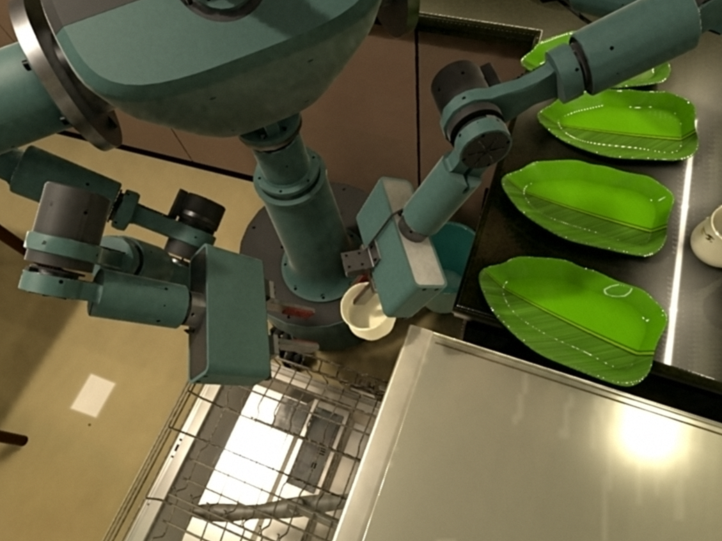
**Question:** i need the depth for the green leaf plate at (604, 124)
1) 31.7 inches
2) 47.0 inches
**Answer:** 1

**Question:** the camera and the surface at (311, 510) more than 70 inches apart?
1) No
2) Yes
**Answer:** 1

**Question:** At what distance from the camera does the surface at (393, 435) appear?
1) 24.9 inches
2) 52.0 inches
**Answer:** 1

